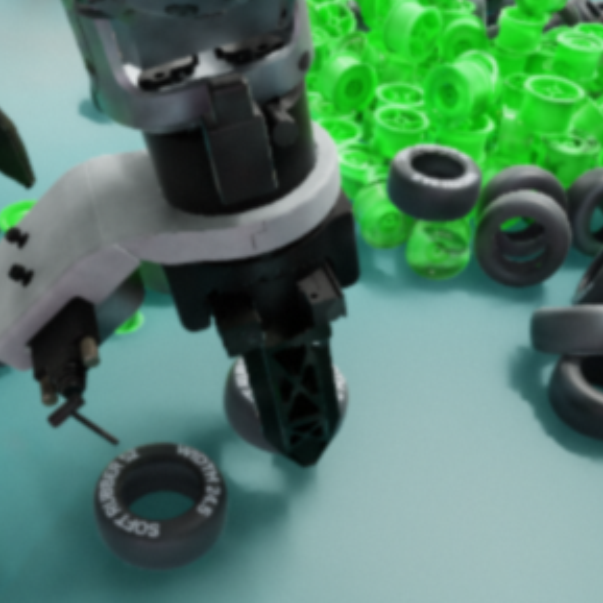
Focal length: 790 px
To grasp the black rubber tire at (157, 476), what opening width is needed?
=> Just about 4.8 centimetres.
